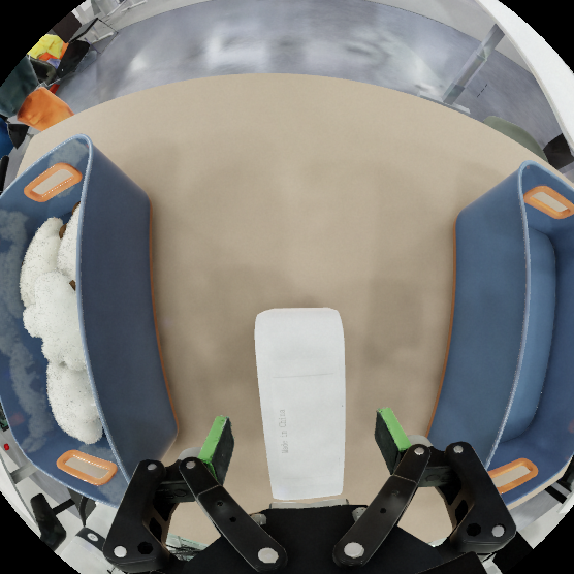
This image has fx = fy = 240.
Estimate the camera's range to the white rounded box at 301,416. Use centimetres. roughly 12.0 centimetres
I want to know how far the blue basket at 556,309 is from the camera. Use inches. roughly 6.5 inches
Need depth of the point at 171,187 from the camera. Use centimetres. roughly 20.0 centimetres
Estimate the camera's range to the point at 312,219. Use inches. roughly 7.7 inches
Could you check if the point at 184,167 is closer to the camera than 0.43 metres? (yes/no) yes
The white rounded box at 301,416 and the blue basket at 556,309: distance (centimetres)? roughly 32.9 centimetres
